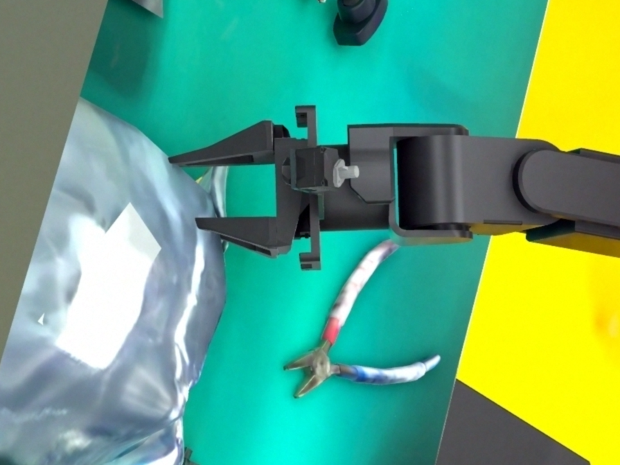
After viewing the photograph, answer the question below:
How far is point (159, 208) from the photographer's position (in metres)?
1.993

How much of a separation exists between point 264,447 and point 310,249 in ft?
0.481

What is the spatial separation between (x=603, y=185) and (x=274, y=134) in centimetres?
22.0

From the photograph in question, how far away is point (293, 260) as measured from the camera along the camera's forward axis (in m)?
2.154

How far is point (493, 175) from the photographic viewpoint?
79.57 inches

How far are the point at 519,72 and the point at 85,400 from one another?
56.2 cm

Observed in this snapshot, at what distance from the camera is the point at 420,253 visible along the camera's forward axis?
2249 mm

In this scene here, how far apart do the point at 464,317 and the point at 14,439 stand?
1.552ft

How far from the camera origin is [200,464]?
207.2cm

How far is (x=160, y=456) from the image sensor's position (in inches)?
78.75

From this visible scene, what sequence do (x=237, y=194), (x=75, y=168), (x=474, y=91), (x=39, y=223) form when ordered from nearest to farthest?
(x=39, y=223)
(x=75, y=168)
(x=237, y=194)
(x=474, y=91)

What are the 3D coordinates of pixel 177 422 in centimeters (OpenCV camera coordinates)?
(-8.6, 12.3, 201.0)

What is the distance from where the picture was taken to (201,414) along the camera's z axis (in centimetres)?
207.8

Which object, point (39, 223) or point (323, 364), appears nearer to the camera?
point (39, 223)

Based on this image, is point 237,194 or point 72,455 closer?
point 72,455

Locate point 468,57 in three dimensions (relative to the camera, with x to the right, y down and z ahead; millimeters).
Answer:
(118, -130, 2308)

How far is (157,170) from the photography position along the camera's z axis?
2014 mm
